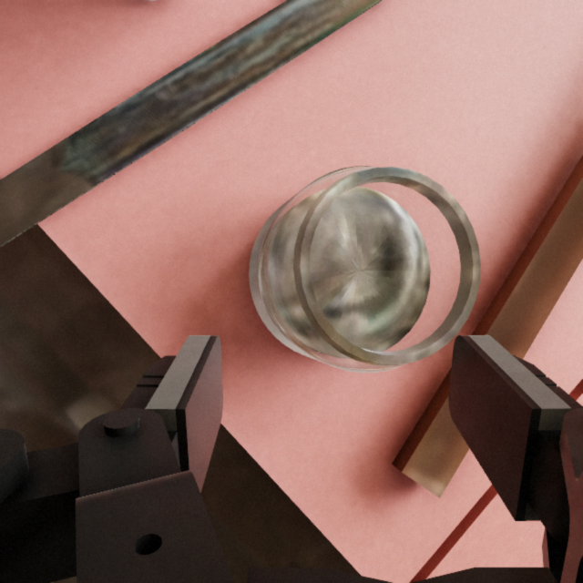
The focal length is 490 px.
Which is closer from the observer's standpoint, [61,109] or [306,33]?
[61,109]

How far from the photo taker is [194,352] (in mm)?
102

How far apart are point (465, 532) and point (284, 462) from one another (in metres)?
0.100

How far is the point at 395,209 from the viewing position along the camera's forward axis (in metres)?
0.200

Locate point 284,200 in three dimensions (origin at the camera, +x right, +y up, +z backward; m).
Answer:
(-0.003, 0.040, -0.218)

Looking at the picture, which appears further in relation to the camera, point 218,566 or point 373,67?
point 373,67

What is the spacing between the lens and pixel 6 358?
0.259 meters

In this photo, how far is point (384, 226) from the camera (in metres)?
0.197

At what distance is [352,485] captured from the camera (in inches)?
8.79

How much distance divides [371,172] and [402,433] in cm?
13.0

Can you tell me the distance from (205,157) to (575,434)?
6.98 inches

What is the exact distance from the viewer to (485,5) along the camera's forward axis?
24.8cm

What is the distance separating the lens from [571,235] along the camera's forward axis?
0.235m

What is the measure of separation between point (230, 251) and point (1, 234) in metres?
0.088

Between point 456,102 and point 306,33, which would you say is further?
point 456,102

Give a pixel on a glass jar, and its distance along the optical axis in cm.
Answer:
[310, 329], 16.4 cm

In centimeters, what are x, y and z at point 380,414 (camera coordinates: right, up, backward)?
(4.1, -5.8, -22.8)

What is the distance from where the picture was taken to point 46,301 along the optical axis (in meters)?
0.264
